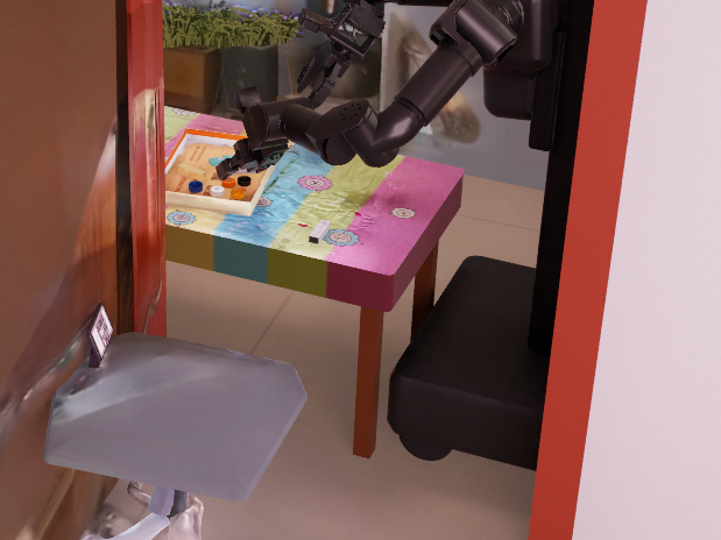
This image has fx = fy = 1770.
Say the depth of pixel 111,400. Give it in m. 3.43 meters.
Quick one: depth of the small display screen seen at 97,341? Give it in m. 3.48 meters.
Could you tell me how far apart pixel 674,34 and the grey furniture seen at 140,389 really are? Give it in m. 1.24 meters.
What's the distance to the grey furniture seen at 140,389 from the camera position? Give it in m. 3.47 meters.
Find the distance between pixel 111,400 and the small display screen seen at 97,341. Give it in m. 0.13 meters.
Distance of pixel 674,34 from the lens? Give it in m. 3.04 meters.
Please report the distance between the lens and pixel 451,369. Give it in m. 3.85 meters.
